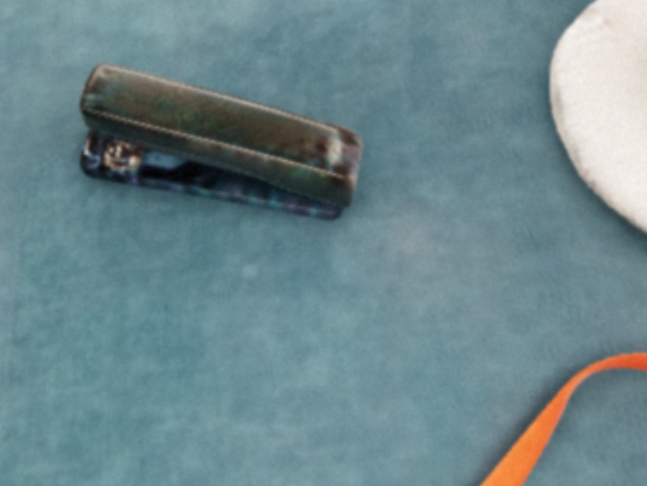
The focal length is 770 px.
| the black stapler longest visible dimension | 4.5 inches |
